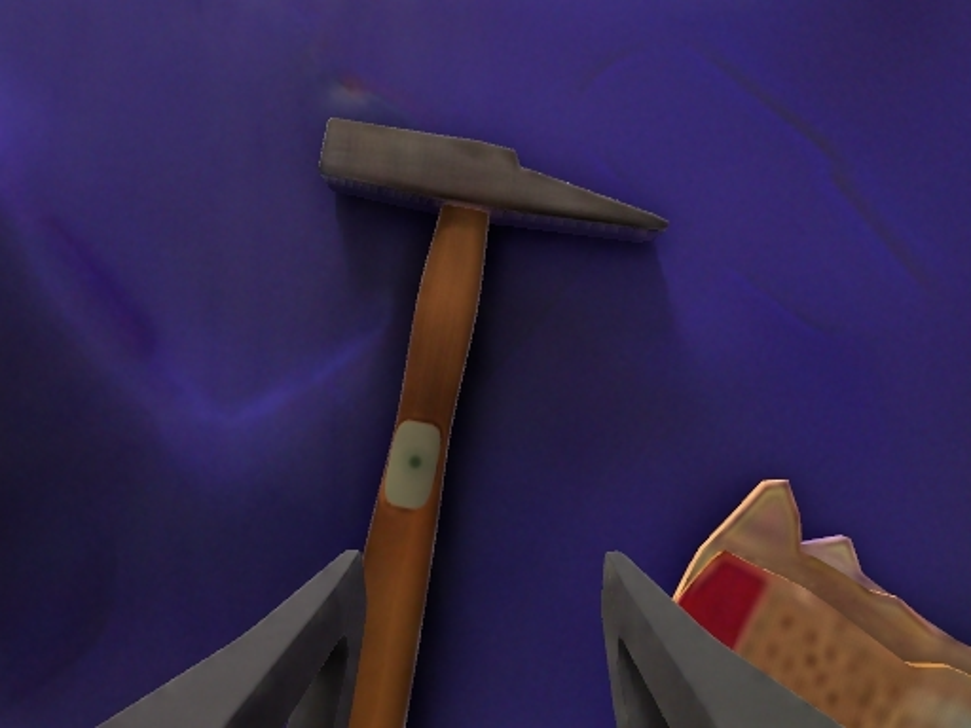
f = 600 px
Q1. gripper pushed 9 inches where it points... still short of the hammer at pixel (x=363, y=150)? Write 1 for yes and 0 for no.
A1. 0

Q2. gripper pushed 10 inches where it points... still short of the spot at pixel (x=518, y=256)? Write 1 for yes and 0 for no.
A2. 0

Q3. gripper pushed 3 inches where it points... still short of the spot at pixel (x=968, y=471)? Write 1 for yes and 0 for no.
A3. 1

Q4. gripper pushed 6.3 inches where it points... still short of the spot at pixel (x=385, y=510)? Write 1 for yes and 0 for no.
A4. 0

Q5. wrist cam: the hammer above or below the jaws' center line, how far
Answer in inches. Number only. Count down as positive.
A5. -3

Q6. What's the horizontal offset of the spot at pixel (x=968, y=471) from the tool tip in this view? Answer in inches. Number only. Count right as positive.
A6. 7

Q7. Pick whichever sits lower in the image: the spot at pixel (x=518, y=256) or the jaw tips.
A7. the jaw tips

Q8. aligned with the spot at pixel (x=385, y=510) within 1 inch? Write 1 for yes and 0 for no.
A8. 0

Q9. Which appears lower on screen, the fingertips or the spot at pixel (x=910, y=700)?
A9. the spot at pixel (x=910, y=700)

